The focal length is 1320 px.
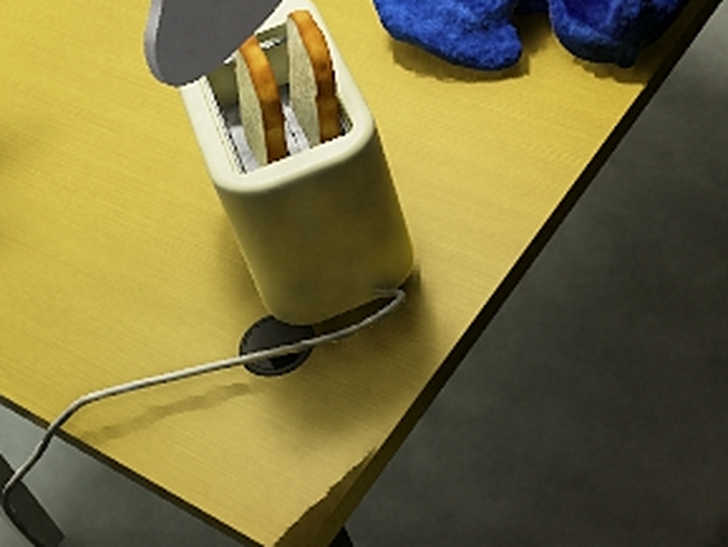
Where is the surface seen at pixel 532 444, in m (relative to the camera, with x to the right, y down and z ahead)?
(0.232, 0.234, 1.814)

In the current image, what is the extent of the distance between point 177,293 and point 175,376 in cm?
10.5

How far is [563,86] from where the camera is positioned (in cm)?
117.8

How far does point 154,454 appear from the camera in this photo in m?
1.021

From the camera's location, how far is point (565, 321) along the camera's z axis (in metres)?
1.931

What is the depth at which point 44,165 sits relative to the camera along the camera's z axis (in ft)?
4.137

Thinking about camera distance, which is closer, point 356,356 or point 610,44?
point 356,356

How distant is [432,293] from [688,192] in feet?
3.554

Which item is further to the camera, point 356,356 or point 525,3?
point 525,3

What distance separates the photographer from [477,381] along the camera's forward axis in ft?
6.231

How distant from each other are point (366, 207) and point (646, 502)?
89.2 cm

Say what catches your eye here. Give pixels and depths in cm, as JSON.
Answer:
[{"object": "toast slice", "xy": [308, 49], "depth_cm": 95.8}]

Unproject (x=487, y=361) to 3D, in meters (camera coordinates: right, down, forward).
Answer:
(0.180, 0.127, 1.917)

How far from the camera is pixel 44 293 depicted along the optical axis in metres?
1.154

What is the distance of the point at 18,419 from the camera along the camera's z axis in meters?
2.044

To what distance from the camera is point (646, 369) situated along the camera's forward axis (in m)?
1.848

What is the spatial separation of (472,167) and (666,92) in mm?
1145
